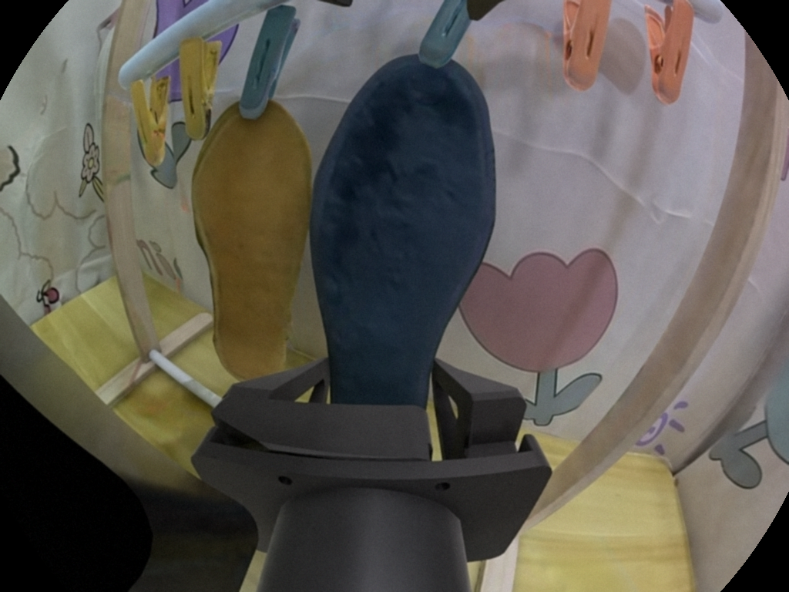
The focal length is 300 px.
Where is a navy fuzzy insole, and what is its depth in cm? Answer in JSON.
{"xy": [372, 251], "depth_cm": 13.7}
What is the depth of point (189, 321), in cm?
34.5
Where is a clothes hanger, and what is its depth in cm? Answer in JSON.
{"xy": [229, 13], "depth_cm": 8.8}
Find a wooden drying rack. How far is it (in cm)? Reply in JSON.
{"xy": [705, 322], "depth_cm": 8.3}
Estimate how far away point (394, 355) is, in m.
0.16
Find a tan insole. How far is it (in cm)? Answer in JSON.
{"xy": [245, 204], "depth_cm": 14.7}
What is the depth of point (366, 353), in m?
0.16
